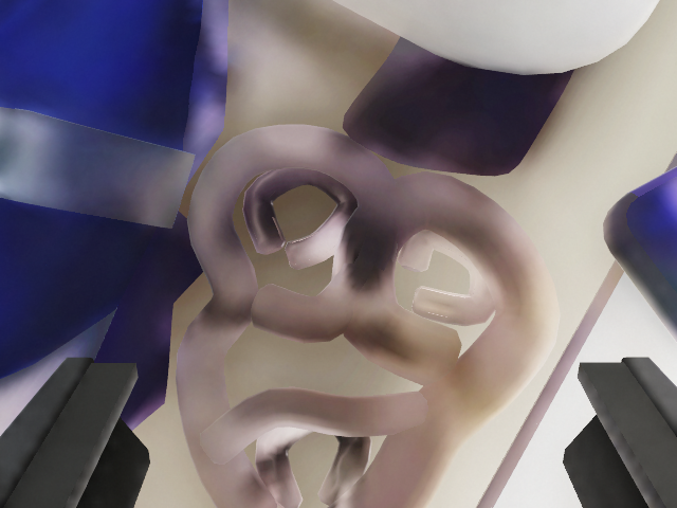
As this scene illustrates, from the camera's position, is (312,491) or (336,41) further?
(336,41)

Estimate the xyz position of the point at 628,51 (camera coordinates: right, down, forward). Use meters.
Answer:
(0.076, -0.053, 0.176)

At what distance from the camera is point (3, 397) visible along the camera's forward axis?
0.141 metres

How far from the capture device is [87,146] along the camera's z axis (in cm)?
14.8

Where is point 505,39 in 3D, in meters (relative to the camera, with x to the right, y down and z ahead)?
(0.029, -0.038, 0.117)

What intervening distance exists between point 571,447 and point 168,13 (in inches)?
5.18

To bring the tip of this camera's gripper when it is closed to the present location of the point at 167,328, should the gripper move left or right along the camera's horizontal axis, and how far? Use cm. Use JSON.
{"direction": "left", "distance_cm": 4.1}

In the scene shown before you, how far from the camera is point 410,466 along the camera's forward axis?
128 mm

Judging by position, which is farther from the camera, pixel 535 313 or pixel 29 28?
pixel 29 28

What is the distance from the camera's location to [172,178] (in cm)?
14.8

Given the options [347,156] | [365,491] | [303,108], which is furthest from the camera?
[303,108]

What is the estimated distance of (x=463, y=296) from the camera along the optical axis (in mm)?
149

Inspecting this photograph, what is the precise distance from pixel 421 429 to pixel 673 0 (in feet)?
0.450

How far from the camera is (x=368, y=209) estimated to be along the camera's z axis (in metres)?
0.147

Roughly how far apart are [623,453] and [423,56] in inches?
3.99

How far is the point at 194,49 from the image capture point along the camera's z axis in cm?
16.3

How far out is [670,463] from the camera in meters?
0.091

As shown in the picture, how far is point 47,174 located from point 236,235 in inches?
1.68

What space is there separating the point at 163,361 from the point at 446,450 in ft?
0.205

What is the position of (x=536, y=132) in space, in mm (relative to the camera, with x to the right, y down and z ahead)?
(47, -29, 160)

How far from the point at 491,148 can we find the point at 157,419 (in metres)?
0.096

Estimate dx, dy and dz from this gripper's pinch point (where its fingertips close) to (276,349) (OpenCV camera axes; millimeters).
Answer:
(-17, -2, 20)

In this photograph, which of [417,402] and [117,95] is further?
[117,95]

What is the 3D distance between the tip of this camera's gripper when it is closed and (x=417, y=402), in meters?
0.014

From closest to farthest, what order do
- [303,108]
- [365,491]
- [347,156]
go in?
[365,491], [347,156], [303,108]

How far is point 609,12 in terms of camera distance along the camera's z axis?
115 millimetres

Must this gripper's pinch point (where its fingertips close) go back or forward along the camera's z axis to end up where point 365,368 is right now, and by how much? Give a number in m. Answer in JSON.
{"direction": "forward", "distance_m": 0.019}
